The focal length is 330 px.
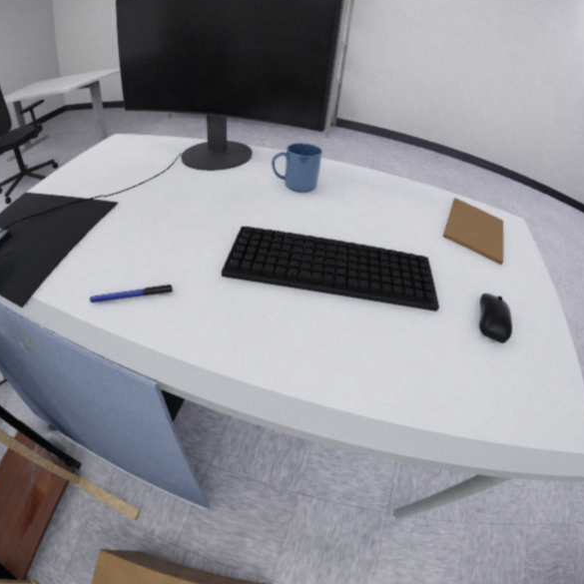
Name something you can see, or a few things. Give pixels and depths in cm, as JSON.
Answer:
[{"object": "pen", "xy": [111, 296], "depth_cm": 46.7}, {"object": "keyboard", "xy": [302, 252], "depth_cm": 56.8}, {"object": "notebook", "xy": [483, 230], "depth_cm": 69.4}, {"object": "computer mouse", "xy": [491, 325], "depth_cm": 46.5}, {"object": "desk mat", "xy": [48, 236], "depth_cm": 57.1}, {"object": "mug", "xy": [302, 169], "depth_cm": 68.5}]

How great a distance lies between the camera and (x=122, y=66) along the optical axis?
0.683m

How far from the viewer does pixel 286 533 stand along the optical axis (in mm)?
816

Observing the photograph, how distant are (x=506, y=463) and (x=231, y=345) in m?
0.413

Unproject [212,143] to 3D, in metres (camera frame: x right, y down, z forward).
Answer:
(-0.219, -0.407, 0.827)

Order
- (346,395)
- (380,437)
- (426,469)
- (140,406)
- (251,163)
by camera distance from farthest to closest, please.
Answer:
(426,469) > (251,163) > (140,406) > (346,395) > (380,437)

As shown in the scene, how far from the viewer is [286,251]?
1.828ft

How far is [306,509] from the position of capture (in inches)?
34.44

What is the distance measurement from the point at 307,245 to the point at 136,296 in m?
0.301

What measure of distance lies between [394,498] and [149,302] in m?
0.965

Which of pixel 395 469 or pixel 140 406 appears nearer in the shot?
pixel 140 406

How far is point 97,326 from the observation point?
43.7 centimetres

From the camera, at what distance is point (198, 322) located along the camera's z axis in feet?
1.514

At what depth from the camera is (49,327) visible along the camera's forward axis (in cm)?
42.3

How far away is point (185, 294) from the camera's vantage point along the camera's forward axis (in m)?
0.496

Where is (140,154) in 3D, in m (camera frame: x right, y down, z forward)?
(-0.452, -0.411, 0.857)

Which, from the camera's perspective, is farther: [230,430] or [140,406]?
[230,430]

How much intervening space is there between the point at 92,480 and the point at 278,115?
1224mm
